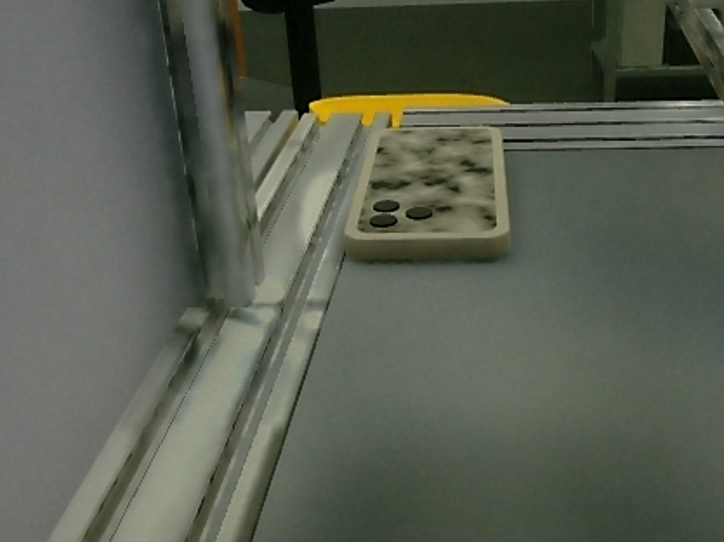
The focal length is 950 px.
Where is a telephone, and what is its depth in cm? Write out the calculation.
Pixel: (407, 185)
Edge pixels: (354, 192), (506, 192)
Span in pixels = 506 - 354 = 152 px
Actual span: about 7.5 cm
Depth = focal length * actual span / span in pixels = 950 * 7.5 / 152 = 46.9 cm
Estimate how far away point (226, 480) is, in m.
0.303
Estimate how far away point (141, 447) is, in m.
0.318
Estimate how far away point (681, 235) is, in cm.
43.8
